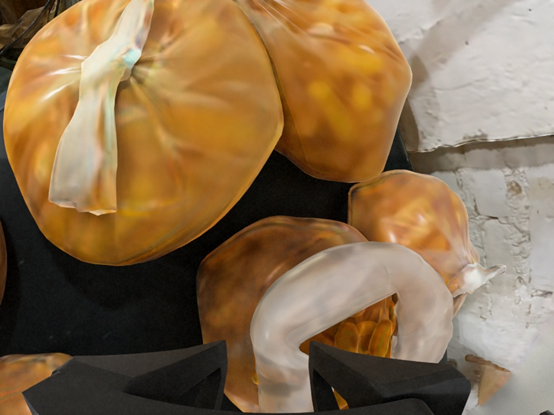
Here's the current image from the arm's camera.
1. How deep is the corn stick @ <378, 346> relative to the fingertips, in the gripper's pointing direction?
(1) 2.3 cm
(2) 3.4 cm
(2) 3.4 cm
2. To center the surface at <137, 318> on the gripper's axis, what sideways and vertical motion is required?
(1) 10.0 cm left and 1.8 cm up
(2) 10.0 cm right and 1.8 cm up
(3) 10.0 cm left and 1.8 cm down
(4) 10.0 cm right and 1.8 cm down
(3) 10.0 cm left and 1.8 cm down
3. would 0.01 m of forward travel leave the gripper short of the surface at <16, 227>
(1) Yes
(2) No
(1) Yes
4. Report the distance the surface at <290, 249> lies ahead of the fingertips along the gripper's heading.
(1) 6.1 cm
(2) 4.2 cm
(2) 4.2 cm
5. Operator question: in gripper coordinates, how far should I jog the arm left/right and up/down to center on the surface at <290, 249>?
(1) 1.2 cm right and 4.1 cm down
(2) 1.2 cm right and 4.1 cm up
(2) 1.2 cm right and 4.1 cm up
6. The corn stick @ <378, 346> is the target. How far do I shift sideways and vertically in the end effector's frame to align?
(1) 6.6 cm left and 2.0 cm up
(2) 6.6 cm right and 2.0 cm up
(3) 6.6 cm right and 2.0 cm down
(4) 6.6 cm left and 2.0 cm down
(3) 6.6 cm right and 2.0 cm down
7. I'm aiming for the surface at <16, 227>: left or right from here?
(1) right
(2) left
(2) left
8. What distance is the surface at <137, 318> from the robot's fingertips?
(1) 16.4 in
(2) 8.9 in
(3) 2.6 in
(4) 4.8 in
(4) 4.8 in
